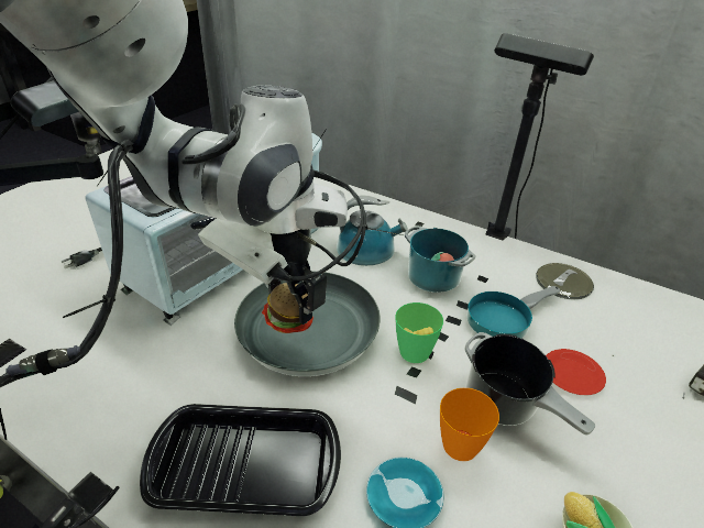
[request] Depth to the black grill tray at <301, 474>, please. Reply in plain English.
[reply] The black grill tray at <301, 474> sits 681 millimetres from the camera.
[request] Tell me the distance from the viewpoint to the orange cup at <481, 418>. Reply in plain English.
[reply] Along the camera's viewing axis, the orange cup at <481, 418> is 715 millimetres out.
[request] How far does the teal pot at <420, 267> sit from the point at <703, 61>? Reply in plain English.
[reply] The teal pot at <420, 267> lies at a distance from the point at <703, 61> of about 839 millimetres.
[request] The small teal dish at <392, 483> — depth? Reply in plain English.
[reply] Seen from the camera, the small teal dish at <392, 483> lies at a depth of 672 millimetres.
